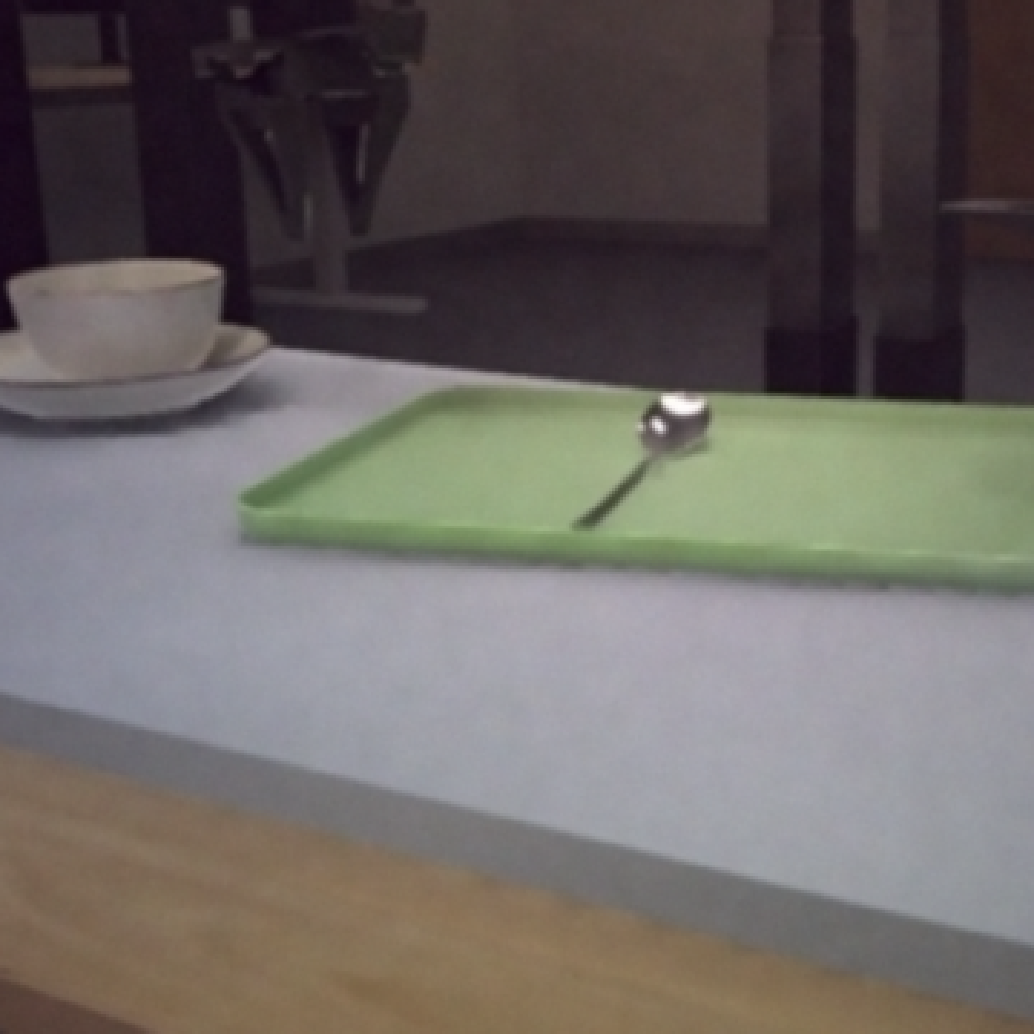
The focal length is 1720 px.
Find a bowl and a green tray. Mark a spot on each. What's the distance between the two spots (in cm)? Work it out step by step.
Bowl: at (61, 325), depth ~ 93.4 cm
Green tray: at (1015, 475), depth ~ 82.2 cm
Gap in the image plane ~ 50.5 cm
Depth gap = 93.4 - 82.2 = 11.2 cm
Distance = sqrt(gap in the image plane**2 + depth gap**2) = sqrt(50.5**2 + 11.2**2) = 51.7 cm
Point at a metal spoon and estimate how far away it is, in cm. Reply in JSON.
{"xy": [682, 417], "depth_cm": 89.4}
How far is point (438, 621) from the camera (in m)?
0.640
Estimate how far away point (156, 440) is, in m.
0.913
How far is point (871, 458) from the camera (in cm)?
85.6
